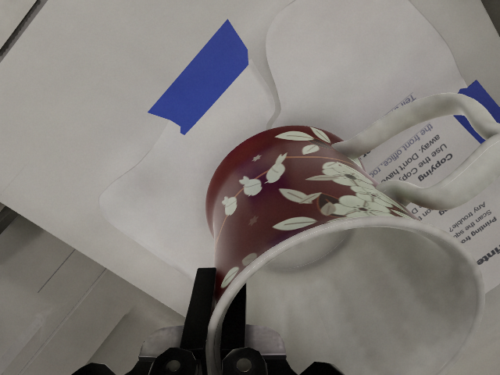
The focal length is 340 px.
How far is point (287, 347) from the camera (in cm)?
15.3
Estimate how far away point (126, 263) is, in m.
0.230
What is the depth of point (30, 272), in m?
0.292
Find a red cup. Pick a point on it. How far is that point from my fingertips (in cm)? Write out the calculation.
Where the fingertips would meet: at (222, 286), depth ≈ 13.4 cm
Red cup: at (320, 214), depth ≈ 10.1 cm
Ahead = object depth - fingertip depth = 10.1 - 13.4 = -3.3 cm
Right of the fingertips ≈ 3.2 cm
Down from the fingertips ≈ -3.1 cm
Total distance = √(ahead² + right² + down²) = √((-3.3)² + 3.2² + (-3.1)²) = 5.5 cm
